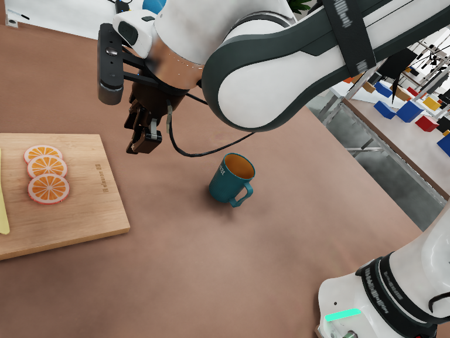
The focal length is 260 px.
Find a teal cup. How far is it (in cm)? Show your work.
Position in the image: (222, 189)
Edge pixels: (223, 202), (247, 158)
Apparent span = √((247 − 223)² + (202 − 158)²) = 50 px
Actual span ≈ 11.8 cm
Depth = focal length × actual span ÷ apparent span = 260 × 11.8 ÷ 50 = 61.4 cm
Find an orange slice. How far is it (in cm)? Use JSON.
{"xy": [45, 185], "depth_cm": 43.2}
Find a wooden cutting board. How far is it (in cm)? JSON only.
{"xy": [89, 172], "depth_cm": 49.7}
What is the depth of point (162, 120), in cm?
73.8
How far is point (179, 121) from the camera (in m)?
0.770
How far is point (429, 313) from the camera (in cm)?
40.0
